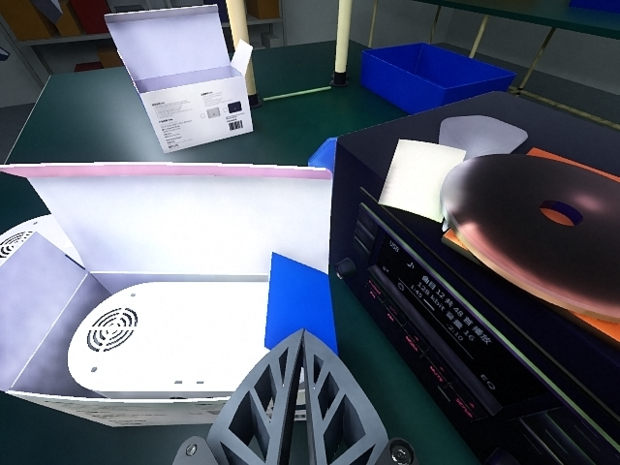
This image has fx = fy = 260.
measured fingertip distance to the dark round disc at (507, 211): 0.12 metres
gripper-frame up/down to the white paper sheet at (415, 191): 0.07 metres up
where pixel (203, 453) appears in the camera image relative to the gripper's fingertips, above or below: below
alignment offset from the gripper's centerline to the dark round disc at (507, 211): 0.10 metres right, 0.06 metres up
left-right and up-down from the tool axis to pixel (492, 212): 0.09 metres right, 0.06 metres up
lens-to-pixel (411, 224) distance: 0.16 metres
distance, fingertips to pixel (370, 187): 0.11 metres
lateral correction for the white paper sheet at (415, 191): 0.07 metres right
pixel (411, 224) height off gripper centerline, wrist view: 0.05 metres up
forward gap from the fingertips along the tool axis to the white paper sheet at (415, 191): 0.05 metres
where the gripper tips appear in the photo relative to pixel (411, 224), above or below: below
